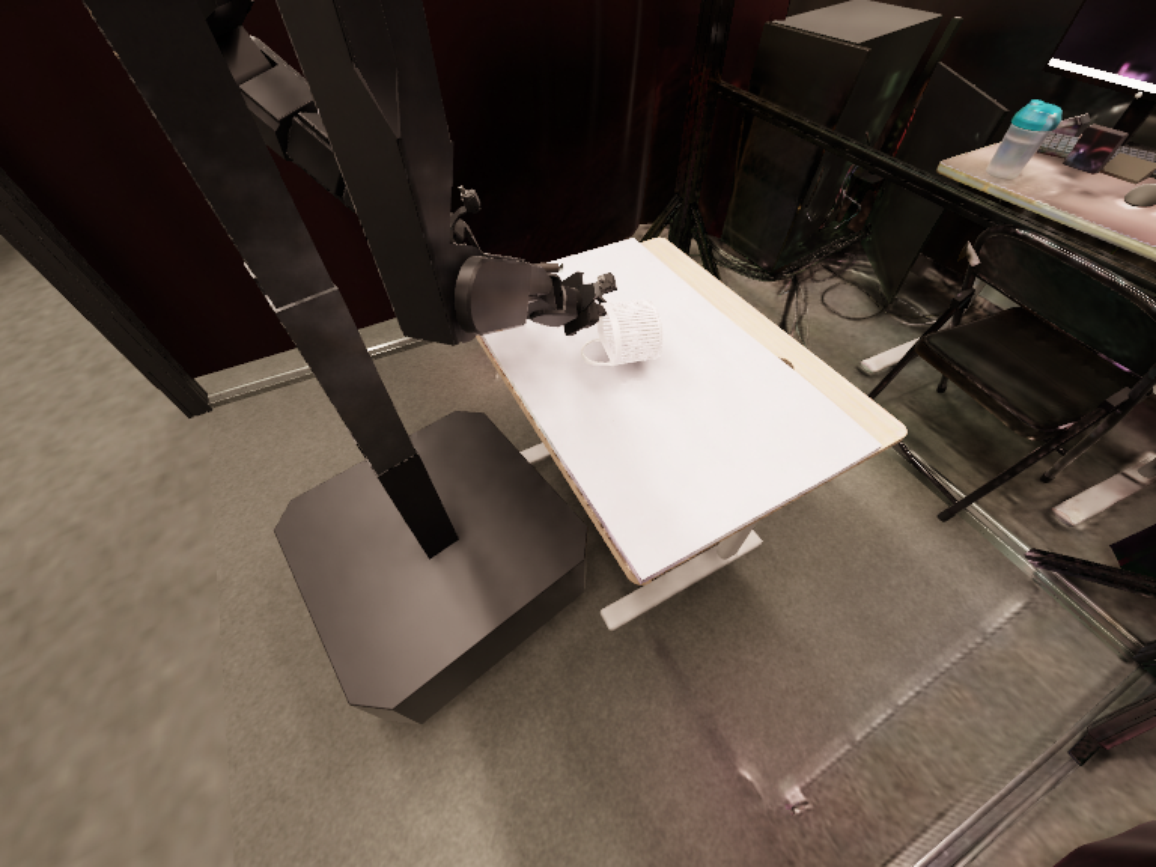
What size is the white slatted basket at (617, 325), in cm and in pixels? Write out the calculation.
Real span ≈ 11.9 cm
Edges: (621, 301), (621, 363)
Span in pixels = 363 - 301 = 62 px
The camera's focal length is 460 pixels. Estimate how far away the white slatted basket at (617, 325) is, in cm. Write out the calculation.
Depth = focal length * real span / span in pixels = 460 * 11.9 / 62 = 88.3 cm
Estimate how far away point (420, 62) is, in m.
0.347
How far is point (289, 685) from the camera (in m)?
1.141
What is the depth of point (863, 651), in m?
1.176
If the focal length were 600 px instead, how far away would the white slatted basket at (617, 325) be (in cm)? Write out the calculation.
Depth = focal length * real span / span in pixels = 600 * 11.9 / 62 = 115.2 cm
